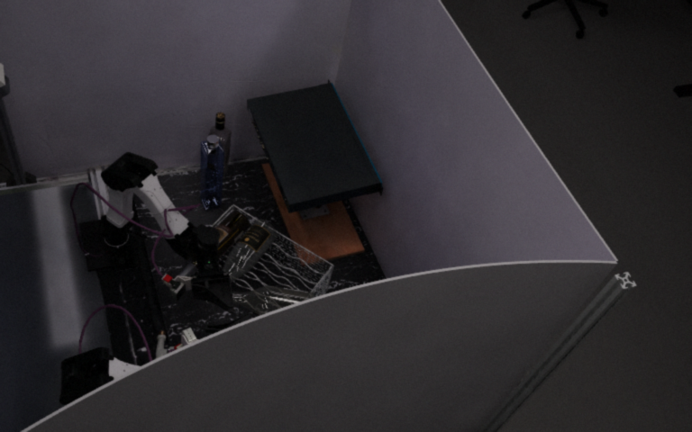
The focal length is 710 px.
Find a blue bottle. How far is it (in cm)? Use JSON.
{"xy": [210, 160], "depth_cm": 214.5}
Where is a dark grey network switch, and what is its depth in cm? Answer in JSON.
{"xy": [313, 127], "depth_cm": 221.3}
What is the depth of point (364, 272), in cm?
229.6
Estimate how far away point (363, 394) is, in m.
1.52
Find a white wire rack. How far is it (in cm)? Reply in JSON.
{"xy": [330, 272], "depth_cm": 211.8}
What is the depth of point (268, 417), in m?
1.46
